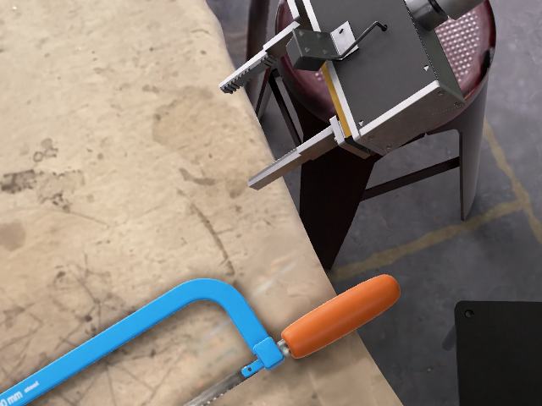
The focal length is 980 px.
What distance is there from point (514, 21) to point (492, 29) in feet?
1.931

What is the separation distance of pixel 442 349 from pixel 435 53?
3.367ft

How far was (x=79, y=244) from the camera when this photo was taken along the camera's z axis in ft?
2.877

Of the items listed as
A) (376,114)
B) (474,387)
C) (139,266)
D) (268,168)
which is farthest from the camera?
(474,387)

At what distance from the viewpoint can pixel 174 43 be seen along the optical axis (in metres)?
0.951

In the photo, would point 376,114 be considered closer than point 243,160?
Yes

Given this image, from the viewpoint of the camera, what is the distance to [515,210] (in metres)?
1.761

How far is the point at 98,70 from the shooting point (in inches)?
37.06

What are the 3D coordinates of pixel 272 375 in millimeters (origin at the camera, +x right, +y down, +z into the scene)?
(1, 146, 832)

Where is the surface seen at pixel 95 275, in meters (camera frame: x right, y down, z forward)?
(-0.155, 0.064, 0.866)

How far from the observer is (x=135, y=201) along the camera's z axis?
891mm

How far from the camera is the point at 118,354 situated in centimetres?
84.0

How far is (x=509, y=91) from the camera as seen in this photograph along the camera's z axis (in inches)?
72.74

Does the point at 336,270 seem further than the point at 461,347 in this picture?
Yes

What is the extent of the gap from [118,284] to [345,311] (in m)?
0.202

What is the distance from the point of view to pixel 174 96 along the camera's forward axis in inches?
36.61

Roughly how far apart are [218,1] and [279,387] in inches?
48.70
